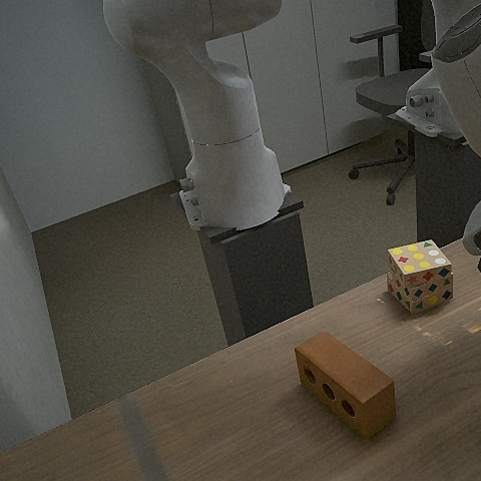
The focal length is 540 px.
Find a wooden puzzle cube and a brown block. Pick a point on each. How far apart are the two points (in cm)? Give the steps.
Wooden puzzle cube: at (421, 272), depth ≈ 61.3 cm
Brown block: at (358, 405), depth ≈ 48.4 cm
Offset in the image plane ≈ 14.5 cm
Depth offset = 61.3 - 48.4 = 12.9 cm
Straight-line distance = √(offset in the image plane² + depth offset²) = √(14.5² + 12.9²) = 19.4 cm
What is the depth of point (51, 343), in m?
2.029
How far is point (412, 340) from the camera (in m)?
0.601
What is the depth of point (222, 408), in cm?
56.3
